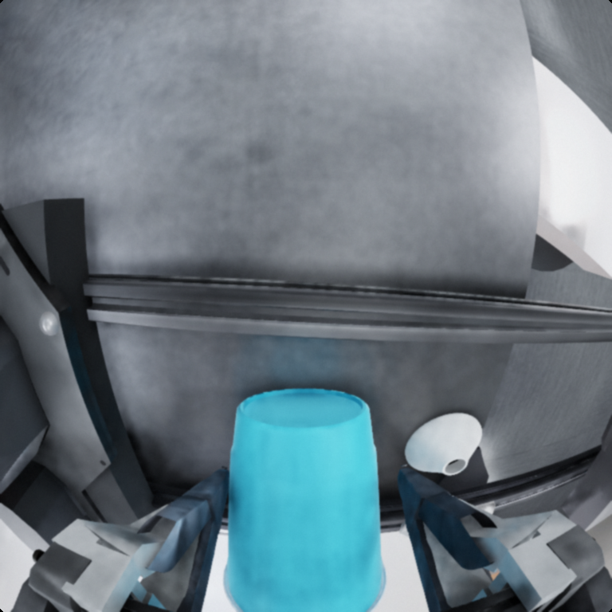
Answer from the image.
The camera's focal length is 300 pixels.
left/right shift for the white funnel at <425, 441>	right 3 inches
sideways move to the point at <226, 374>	left 2 inches
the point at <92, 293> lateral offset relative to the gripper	left 4 inches
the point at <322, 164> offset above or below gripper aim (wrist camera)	up 6 inches
